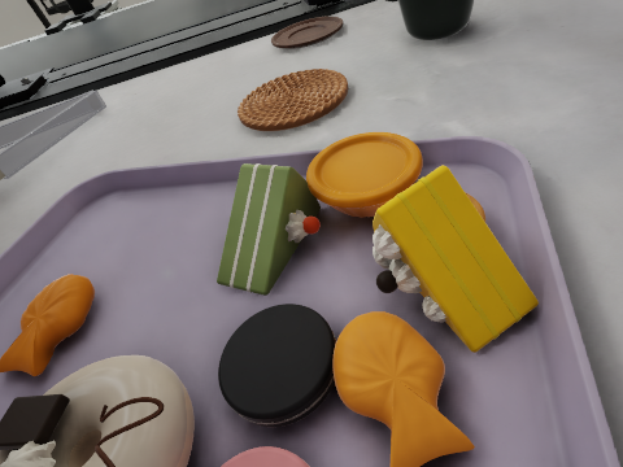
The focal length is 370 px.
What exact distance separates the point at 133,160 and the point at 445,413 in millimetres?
317

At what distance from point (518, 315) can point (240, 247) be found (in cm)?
12.8

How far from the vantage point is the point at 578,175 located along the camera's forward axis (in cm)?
18.5

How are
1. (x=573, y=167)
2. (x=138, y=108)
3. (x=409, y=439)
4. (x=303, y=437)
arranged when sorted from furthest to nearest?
(x=138, y=108) > (x=573, y=167) > (x=303, y=437) > (x=409, y=439)

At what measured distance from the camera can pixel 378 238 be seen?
5.49 inches

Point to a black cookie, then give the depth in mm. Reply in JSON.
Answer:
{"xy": [269, 378], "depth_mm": 139}

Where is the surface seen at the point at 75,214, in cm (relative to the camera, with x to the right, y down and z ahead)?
(-17.0, -1.4, 28.5)

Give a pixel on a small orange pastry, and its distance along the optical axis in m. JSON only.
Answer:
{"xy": [55, 318], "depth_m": 0.191}

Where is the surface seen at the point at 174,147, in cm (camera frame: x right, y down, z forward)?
(-11.8, -7.5, 33.4)

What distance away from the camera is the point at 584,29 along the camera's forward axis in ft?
0.97

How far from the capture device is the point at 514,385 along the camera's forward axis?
0.12 meters

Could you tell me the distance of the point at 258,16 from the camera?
1.950ft

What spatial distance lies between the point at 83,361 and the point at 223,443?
90mm

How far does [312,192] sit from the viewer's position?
19.7 cm

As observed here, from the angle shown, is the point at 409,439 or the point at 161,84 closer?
the point at 409,439

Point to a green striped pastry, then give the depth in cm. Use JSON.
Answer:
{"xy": [279, 208], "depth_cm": 18.4}

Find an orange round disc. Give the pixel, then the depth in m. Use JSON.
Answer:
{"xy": [384, 165], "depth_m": 0.196}

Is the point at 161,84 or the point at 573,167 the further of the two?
the point at 161,84

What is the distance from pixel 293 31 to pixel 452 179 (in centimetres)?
42.6

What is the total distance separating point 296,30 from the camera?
0.48m

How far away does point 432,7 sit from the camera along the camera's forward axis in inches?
12.95
